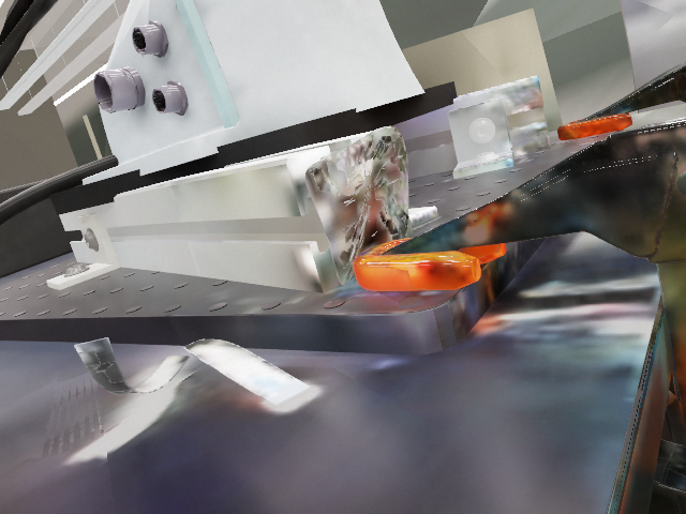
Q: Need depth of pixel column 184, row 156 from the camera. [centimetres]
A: 25.1
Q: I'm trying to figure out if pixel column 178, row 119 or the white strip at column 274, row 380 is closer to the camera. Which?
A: white strip at column 274, row 380
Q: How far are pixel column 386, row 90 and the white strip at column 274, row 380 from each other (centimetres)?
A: 17.3
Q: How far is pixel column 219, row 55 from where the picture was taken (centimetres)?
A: 25.1
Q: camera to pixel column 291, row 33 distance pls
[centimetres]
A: 25.7
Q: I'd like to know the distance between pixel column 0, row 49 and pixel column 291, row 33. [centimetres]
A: 13.1
